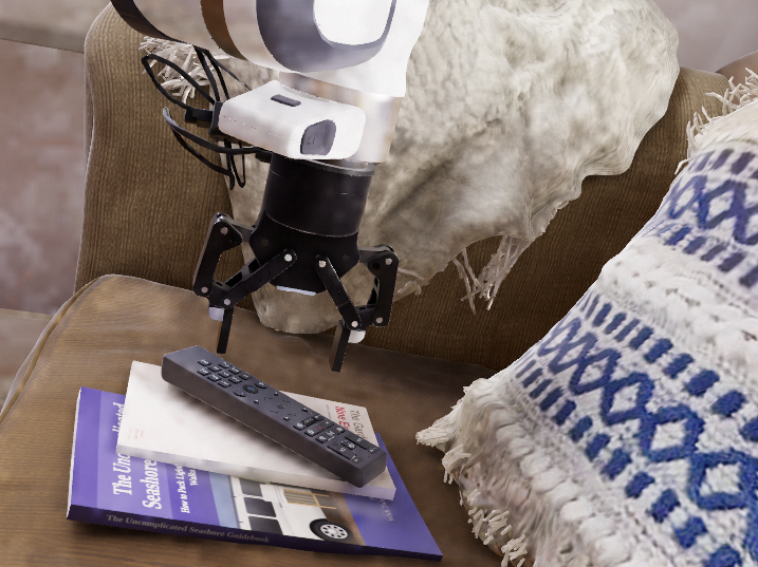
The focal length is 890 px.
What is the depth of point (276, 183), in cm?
62.6
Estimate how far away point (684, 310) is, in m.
0.55
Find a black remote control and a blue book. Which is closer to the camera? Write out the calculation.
Black remote control: pixel (206, 369), depth: about 64.2 cm
Blue book: pixel (308, 524), depth: about 54.9 cm
Compare the depths: 54.9 < 64.2
Answer: blue book
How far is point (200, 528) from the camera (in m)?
0.52
